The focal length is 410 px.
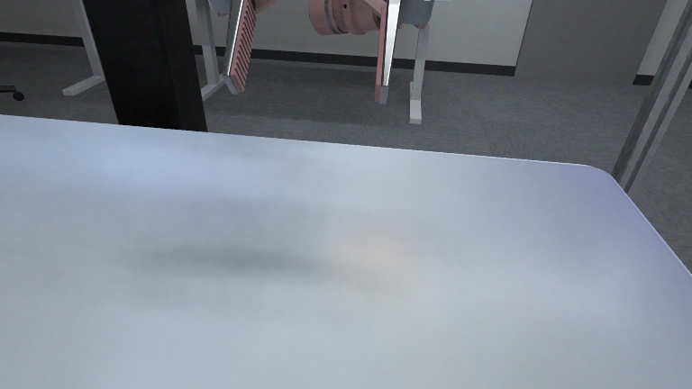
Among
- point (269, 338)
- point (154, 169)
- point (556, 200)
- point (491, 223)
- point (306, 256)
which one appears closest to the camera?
point (269, 338)

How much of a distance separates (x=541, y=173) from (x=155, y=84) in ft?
2.339

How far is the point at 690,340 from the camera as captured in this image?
0.337 m

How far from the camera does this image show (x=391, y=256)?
413 mm

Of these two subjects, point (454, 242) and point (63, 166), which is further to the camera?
point (63, 166)

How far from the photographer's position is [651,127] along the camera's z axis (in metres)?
0.558

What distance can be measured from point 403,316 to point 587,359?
0.144 meters

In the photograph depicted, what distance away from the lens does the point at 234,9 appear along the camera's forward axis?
25.1 cm

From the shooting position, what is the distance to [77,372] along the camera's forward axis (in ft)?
0.977

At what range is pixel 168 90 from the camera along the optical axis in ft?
2.667

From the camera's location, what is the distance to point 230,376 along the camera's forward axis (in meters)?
0.298

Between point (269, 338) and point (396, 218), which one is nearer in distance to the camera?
point (269, 338)

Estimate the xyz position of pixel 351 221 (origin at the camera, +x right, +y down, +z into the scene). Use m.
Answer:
(0.007, 0.031, 0.459)

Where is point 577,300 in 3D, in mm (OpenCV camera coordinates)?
(209, 96, 371)

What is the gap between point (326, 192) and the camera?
50.8 centimetres

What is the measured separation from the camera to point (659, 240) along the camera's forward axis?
447mm

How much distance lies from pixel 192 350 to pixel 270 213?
0.602ft

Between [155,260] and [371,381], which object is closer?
[371,381]

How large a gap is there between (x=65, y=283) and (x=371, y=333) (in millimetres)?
278

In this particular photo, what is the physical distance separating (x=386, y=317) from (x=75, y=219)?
35.4cm

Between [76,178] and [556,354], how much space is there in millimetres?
561

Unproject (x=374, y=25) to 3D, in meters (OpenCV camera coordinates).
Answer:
(0.039, -0.230, 0.560)

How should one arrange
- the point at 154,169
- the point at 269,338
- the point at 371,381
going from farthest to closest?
the point at 154,169 > the point at 269,338 > the point at 371,381
